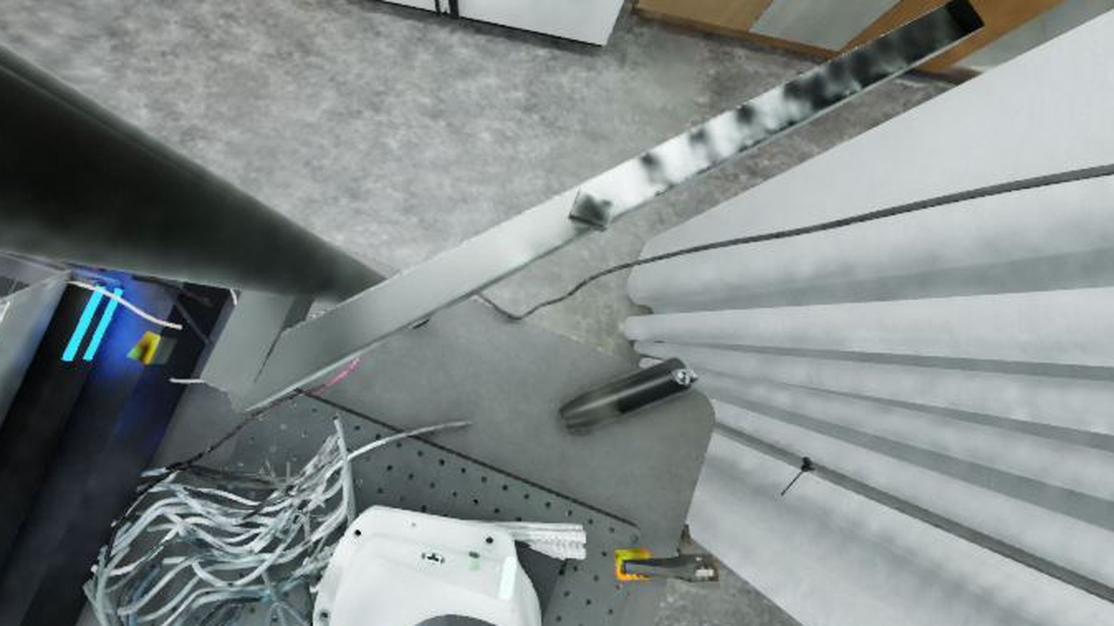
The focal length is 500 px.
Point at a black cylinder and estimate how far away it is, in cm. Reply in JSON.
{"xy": [613, 393], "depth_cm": 54.9}
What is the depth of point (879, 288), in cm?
68.5
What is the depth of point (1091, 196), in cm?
39.8
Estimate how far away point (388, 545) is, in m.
0.48
